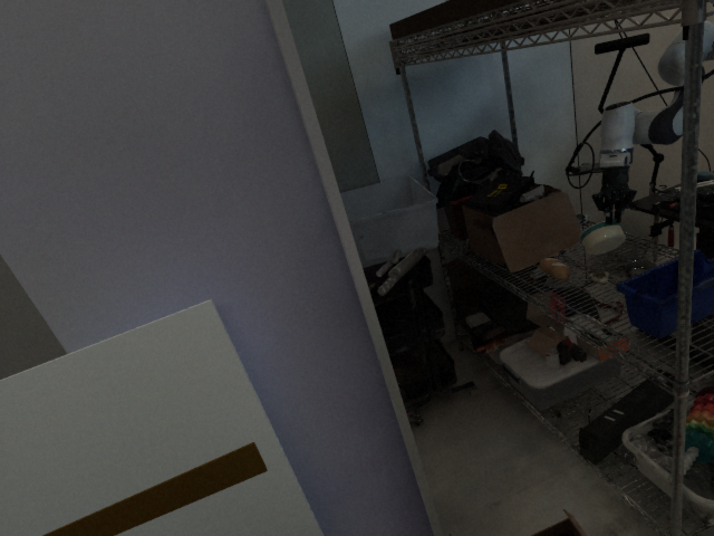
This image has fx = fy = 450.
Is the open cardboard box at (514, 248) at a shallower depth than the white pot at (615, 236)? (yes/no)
No.
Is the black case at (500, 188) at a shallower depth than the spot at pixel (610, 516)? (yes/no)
No.
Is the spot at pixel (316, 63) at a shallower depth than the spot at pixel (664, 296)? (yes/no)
No.
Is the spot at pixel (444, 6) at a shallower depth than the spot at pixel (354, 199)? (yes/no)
Yes.
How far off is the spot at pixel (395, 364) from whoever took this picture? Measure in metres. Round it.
~2.3 meters.
